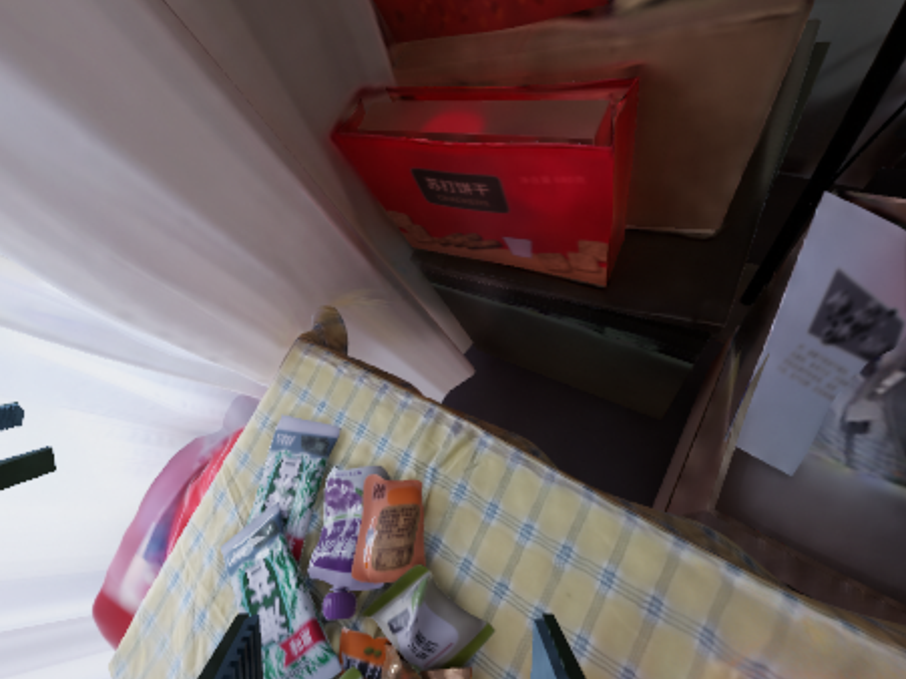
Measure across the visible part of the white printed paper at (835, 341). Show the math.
Real size ≈ 26.7 cm
Edge pixels: (785, 473), (883, 219)
Size in pixels = sqrt((883 - 785)^2 + (473 - 219)^2) = 272 px
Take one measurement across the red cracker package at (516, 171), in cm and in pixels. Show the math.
Real size ≈ 33.2 cm
Edge pixels: (349, 158), (630, 181)
Size in pixels = sqrt((630 - 349)^2 + (181 - 158)^2) = 282 px
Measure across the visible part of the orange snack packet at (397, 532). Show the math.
Real size ≈ 5.4 cm
Edge pixels: (360, 527), (423, 536)
Size in pixels = sqrt((423 - 360)^2 + (536 - 527)^2) = 64 px
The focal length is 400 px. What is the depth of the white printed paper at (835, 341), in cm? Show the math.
Depth = focal length * real size / size in pixels = 400 * 26.7 / 272 = 39.3 cm
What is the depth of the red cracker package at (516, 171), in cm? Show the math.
Depth = focal length * real size / size in pixels = 400 * 33.2 / 282 = 47.1 cm
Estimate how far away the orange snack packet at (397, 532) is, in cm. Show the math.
Depth = focal length * real size / size in pixels = 400 * 5.4 / 64 = 33.8 cm
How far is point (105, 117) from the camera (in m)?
0.321
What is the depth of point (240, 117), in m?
0.351
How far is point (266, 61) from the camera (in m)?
0.388
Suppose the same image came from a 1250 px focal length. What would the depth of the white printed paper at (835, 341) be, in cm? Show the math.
Depth = focal length * real size / size in pixels = 1250 * 26.7 / 272 = 122.7 cm
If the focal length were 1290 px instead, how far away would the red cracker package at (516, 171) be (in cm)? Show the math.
Depth = focal length * real size / size in pixels = 1290 * 33.2 / 282 = 151.9 cm
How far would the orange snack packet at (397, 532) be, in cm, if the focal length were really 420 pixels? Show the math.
Depth = focal length * real size / size in pixels = 420 * 5.4 / 64 = 35.4 cm
